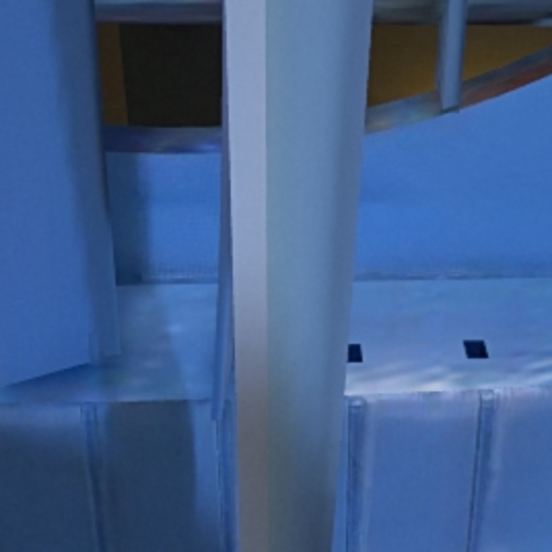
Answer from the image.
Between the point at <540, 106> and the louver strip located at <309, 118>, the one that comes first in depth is the louver strip located at <309, 118>.
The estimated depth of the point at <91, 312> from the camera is twenty-six centimetres.
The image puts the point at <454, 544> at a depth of twenty-eight centimetres.
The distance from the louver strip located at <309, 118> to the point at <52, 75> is sixteen centimetres.
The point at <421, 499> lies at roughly twenty-seven centimetres from the camera.
